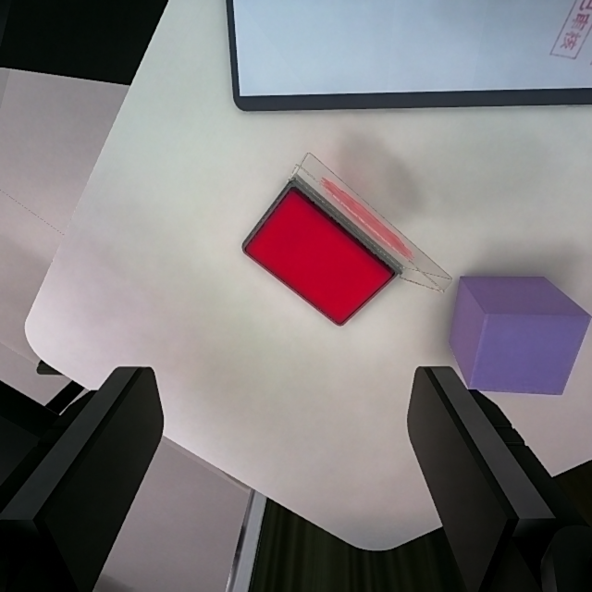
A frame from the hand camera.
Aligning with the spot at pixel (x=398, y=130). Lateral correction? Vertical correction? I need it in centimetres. Right: 7.8 cm, then up: 6.1 cm.
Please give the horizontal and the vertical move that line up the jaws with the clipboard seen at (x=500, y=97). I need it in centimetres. Right: 14.2 cm, then up: 8.1 cm.
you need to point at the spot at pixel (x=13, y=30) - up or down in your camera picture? Up.
